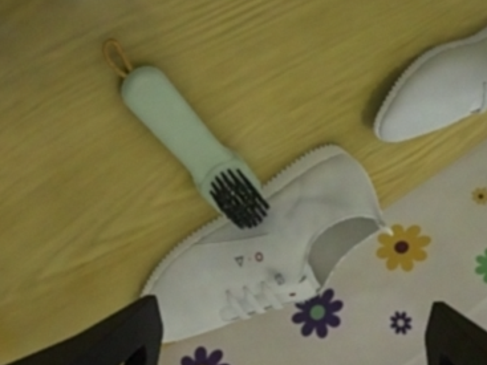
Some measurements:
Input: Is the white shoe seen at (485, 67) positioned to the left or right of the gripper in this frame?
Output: right
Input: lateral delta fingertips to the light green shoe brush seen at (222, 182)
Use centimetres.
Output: 5.6 cm to the left
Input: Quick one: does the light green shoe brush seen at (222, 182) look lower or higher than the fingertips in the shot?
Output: higher
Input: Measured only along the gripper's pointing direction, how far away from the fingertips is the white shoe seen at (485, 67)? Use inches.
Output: about 11.2 in
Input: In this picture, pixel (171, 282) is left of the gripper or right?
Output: left
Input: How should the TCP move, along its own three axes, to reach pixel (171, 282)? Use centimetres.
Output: 10.9 cm to the left, 14.0 cm down, 19.5 cm forward
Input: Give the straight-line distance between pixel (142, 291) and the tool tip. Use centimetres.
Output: about 28.8 cm
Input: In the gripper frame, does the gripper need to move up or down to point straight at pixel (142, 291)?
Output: down
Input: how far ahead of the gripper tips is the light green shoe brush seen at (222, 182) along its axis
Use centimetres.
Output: about 18.9 cm
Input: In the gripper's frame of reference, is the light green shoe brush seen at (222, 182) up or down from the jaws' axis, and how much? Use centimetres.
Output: 4.4 cm down
